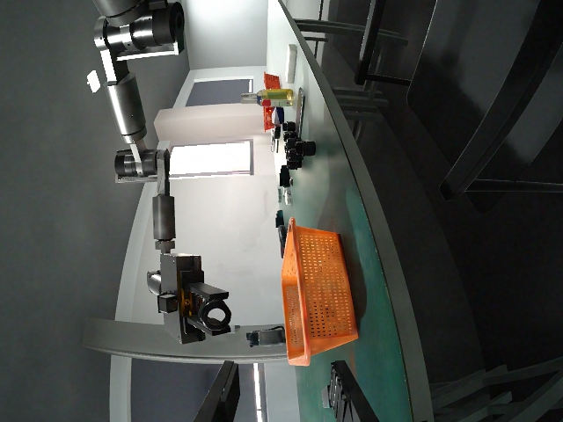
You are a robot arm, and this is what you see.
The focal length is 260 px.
the black phone at x=301, y=103 depth estimate ... 76 centimetres
the orange plastic basket at x=327, y=262 depth (from camera) ... 44 centimetres
the white case at x=292, y=55 distance from viewpoint ... 83 centimetres
range the white case at x=292, y=55 to the clear bottle at x=266, y=98 ... 20 centimetres
distance camera to the clear bottle at x=266, y=98 ... 96 centimetres
range to pixel x=521, y=371 ... 45 centimetres
farther of pixel x=316, y=367 and pixel x=375, y=126 ... pixel x=375, y=126
